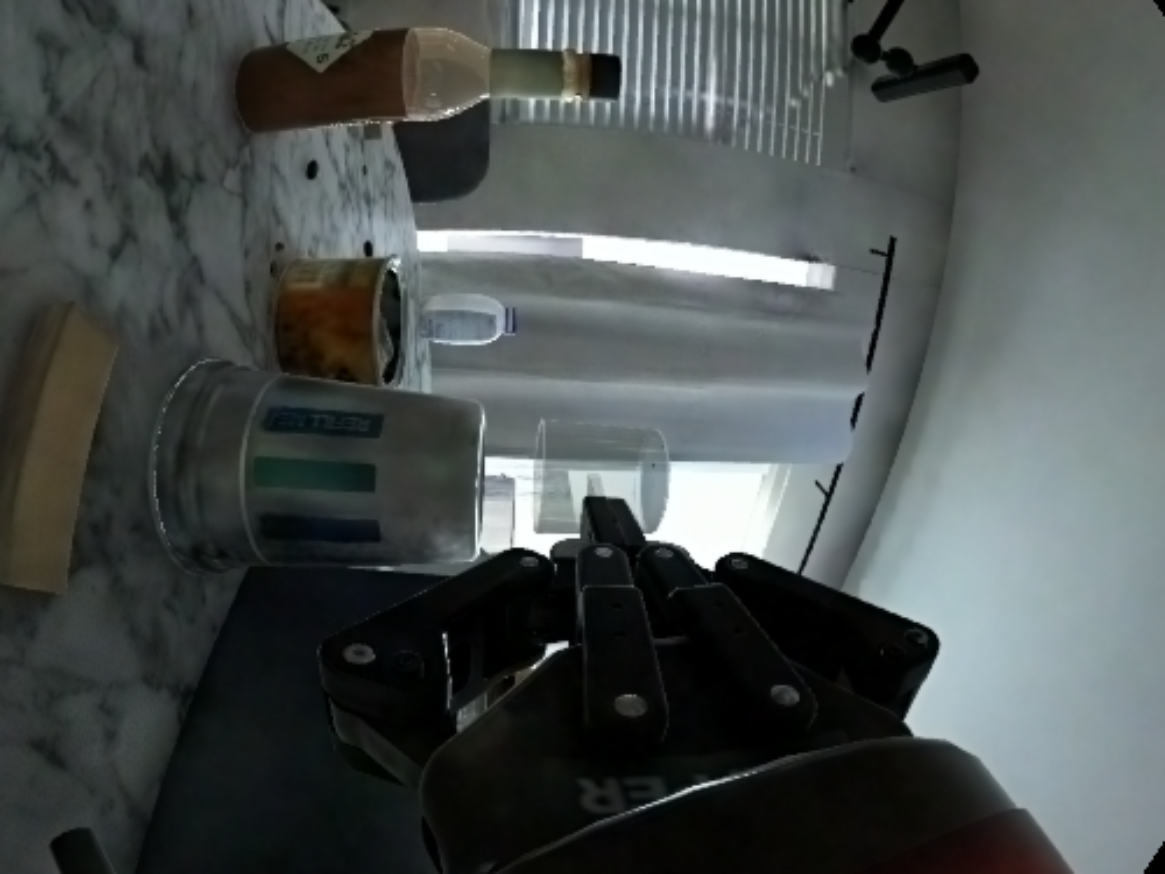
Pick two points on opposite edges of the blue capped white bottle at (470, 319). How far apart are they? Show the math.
True size ~ 12.1 cm
Edges: (419, 319), (505, 319)
Apparent size = 505 - 419 = 86 px
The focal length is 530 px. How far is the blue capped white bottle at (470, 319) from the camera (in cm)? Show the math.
Depth = focal length * true size / apparent size = 530 * 12.1 / 86 = 74.6 cm
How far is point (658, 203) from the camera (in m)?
1.562
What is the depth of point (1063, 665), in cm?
87.2
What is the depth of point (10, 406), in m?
0.097
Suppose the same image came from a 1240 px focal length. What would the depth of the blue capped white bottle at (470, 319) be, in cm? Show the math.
Depth = focal length * true size / apparent size = 1240 * 12.1 / 86 = 174.5 cm
